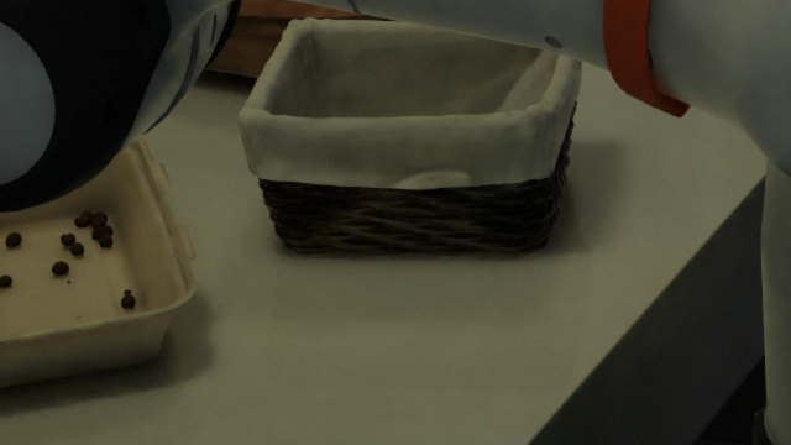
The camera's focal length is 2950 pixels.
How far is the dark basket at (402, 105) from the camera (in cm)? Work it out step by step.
Real span ~ 18.8 cm
Opposite edges: (241, 133), (569, 147)
Span in pixels = sqrt((569 - 241)**2 + (147 - 133)**2) = 328 px
Distance = focal length * real span / span in pixels = 2950 * 18.8 / 328 = 169.1 cm
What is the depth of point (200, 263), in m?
1.716
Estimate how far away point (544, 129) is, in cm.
165.4
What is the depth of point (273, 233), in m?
1.744
